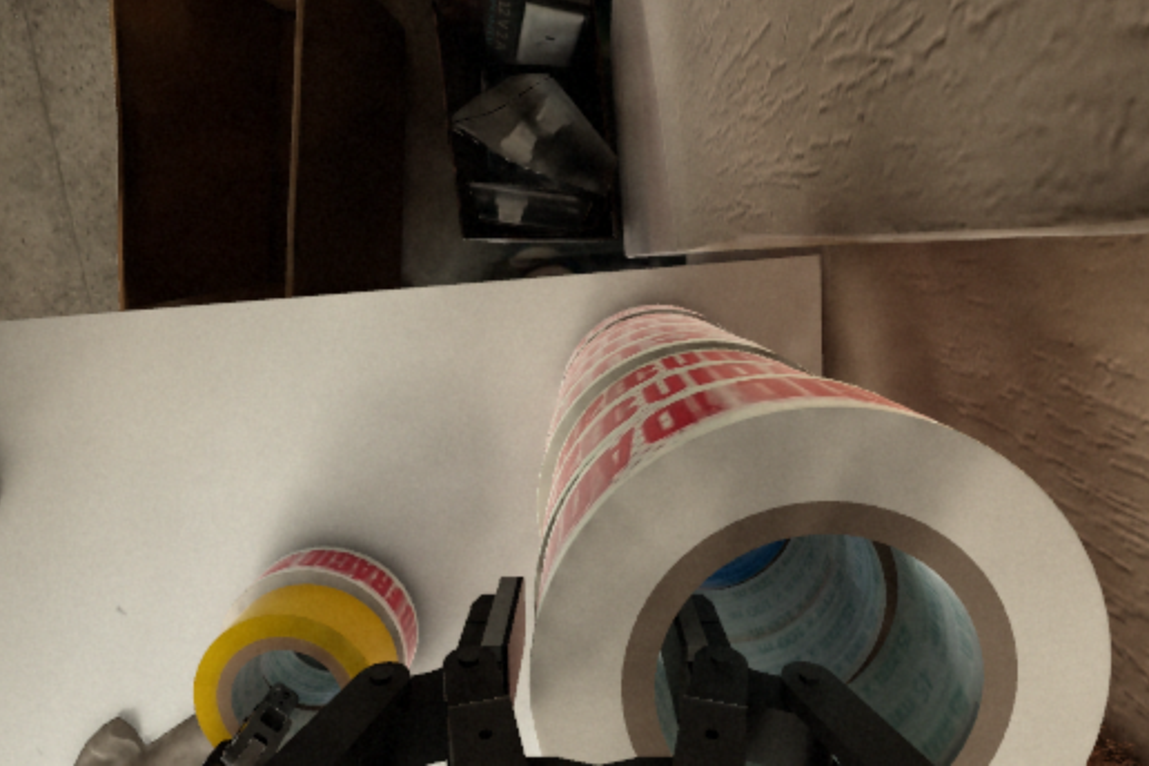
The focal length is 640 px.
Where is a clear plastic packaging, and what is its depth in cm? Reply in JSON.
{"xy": [504, 201], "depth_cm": 90.6}
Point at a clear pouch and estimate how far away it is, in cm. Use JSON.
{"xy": [537, 130], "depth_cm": 88.1}
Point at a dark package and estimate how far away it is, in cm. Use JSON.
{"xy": [542, 21], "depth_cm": 86.0}
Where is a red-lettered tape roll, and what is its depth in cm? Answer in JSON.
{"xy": [339, 568], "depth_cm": 48.0}
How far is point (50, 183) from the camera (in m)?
1.203
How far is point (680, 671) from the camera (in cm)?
15.4
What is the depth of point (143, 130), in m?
0.823
